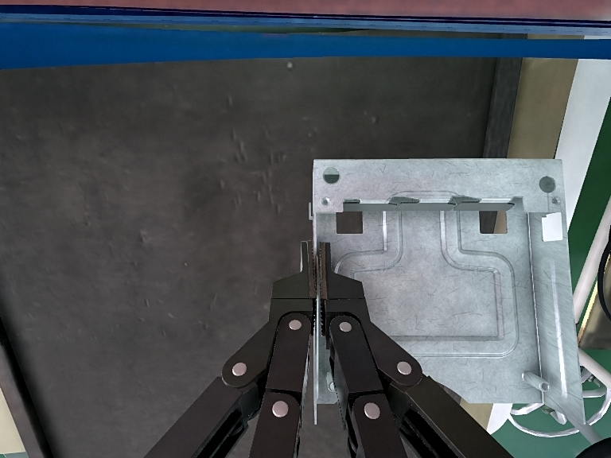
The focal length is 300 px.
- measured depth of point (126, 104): 10 inches.
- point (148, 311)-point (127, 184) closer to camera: Point (127, 184).
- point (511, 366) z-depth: 6 inches.
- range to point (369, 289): 6 inches.
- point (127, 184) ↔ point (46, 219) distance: 3 inches.
